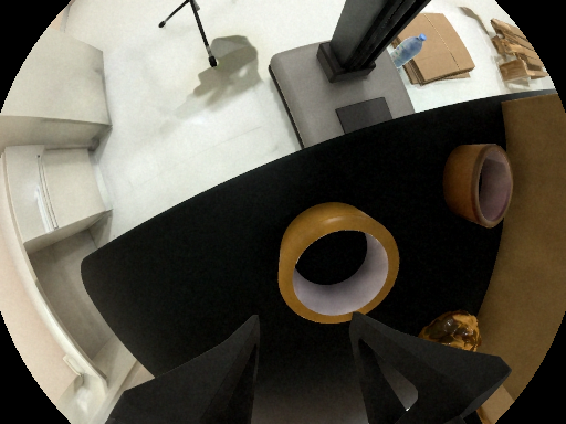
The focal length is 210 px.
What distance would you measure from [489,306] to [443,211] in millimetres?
225

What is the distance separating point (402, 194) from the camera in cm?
17.5

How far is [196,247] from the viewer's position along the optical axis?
19.1 centimetres

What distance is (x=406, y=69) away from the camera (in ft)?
2.312

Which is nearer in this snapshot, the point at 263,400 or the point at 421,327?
the point at 421,327

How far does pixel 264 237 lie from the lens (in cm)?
18.7

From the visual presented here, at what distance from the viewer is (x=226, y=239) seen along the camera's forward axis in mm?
188

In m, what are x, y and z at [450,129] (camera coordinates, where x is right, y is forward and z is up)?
(0.179, 0.157, 0.088)

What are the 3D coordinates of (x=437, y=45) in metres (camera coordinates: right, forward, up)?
(0.817, 0.614, 0.882)

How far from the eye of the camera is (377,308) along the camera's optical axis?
0.671 ft

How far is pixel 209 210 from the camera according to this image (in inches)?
7.16

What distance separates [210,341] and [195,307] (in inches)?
2.36

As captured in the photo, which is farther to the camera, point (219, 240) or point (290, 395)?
point (290, 395)

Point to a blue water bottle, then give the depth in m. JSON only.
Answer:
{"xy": [412, 45], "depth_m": 0.517}

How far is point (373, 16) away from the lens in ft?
0.792

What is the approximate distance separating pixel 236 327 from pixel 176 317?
0.080 m

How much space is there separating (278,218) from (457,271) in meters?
0.243

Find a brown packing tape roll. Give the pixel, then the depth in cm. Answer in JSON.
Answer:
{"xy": [467, 180], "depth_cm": 13.3}

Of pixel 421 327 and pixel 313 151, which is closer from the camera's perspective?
pixel 313 151
